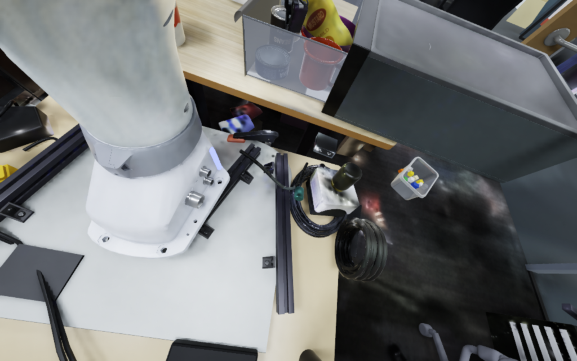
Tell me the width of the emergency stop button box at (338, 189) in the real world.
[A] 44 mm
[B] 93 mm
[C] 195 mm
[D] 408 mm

B

